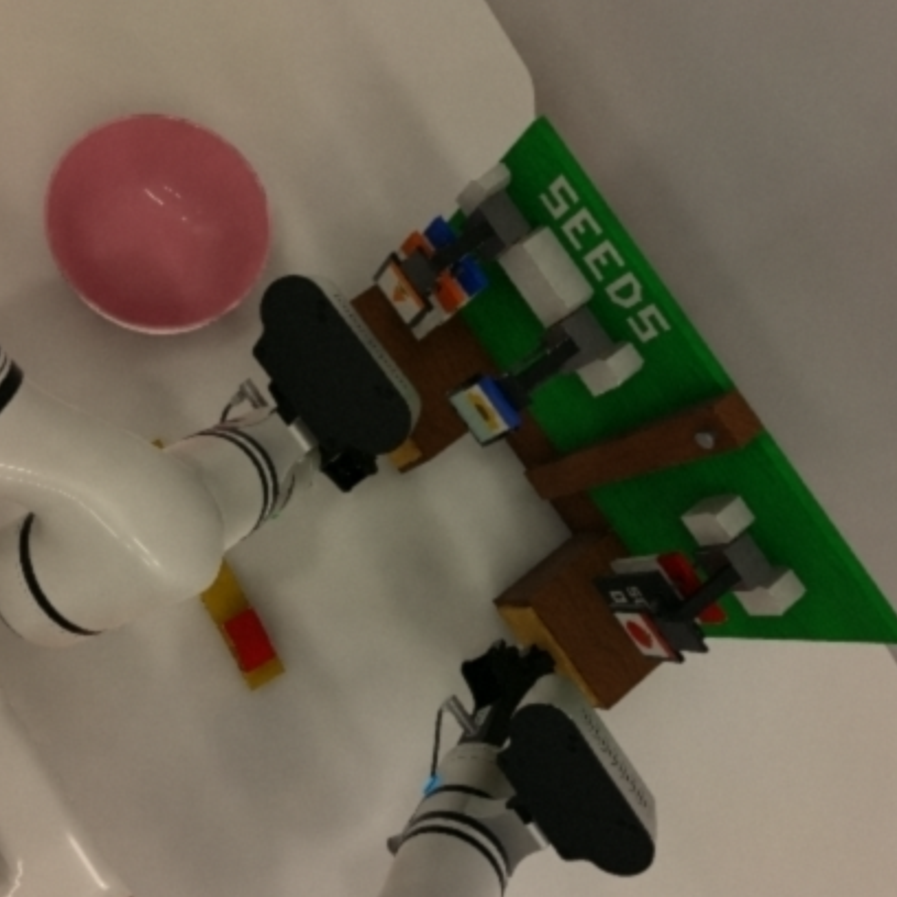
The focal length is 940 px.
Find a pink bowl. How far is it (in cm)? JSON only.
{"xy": [187, 247], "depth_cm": 68.9}
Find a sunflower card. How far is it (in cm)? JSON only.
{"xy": [500, 412], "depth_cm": 50.2}
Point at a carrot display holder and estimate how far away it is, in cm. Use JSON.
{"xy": [410, 304], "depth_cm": 52.5}
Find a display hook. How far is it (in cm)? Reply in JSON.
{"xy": [640, 623], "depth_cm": 52.7}
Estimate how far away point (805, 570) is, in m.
0.522
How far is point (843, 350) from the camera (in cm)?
66.2
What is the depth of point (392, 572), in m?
0.699
